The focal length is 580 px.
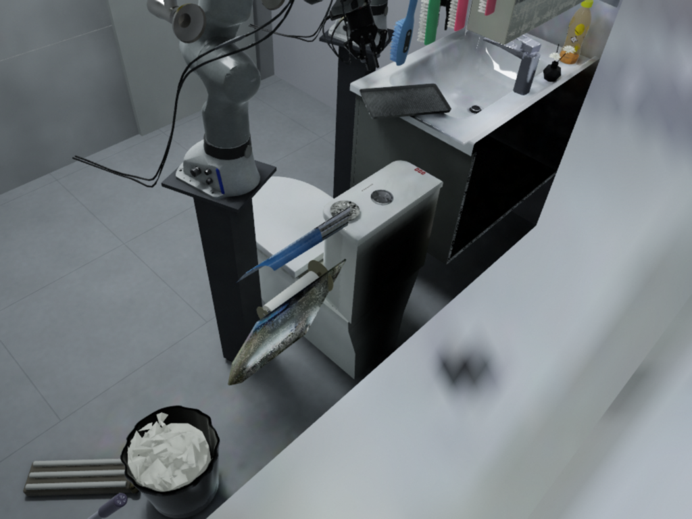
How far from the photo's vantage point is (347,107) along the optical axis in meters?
2.347

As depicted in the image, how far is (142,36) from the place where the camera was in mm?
2787

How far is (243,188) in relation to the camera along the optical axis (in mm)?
1507

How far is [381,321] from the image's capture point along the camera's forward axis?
2.006m

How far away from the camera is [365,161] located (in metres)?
2.144

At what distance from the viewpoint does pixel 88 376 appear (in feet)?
6.821

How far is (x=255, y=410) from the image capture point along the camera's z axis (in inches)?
79.41

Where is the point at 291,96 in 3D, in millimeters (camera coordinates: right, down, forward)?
(-321, -959, 3434)

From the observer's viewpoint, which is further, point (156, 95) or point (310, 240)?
point (156, 95)

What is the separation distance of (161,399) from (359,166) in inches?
43.21

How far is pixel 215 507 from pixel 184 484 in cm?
21.4

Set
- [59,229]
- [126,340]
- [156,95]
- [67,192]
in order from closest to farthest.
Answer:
[126,340]
[59,229]
[67,192]
[156,95]

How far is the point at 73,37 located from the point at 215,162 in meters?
1.618

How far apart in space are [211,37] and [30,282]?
158.3cm

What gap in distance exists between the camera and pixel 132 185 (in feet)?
9.235

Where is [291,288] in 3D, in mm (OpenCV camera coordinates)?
(-138, 73, 1477)

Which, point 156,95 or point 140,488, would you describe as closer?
point 140,488
